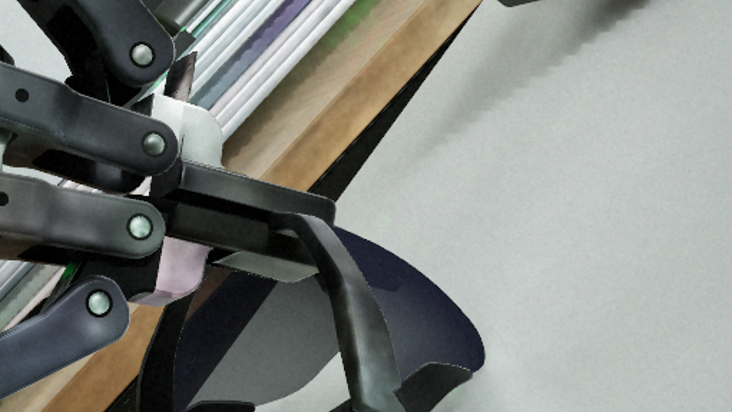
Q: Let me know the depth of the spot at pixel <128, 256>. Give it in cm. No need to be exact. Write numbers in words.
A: Thirty-seven centimetres.
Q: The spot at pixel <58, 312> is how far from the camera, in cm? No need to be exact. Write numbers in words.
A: Thirty-five centimetres.
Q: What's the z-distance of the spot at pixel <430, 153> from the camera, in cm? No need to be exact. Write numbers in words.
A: Fifty-four centimetres.
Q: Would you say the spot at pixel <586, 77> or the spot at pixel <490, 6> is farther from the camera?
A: The spot at pixel <490, 6>.
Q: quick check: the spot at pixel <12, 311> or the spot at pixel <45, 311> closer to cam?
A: The spot at pixel <45, 311>.
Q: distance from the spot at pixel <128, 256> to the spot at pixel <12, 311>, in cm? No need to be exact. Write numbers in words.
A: Forty centimetres.
